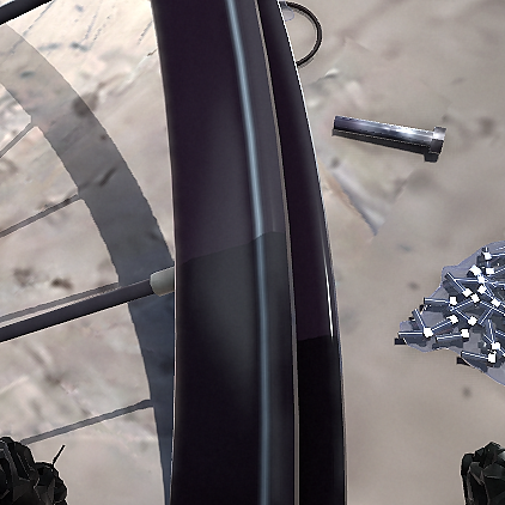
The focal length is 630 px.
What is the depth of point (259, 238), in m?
0.063
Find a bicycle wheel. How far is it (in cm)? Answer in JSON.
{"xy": [239, 370], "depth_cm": 6.1}
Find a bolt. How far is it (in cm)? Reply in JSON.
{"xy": [434, 137], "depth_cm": 25.6}
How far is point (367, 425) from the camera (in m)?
0.229
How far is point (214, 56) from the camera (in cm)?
7.2
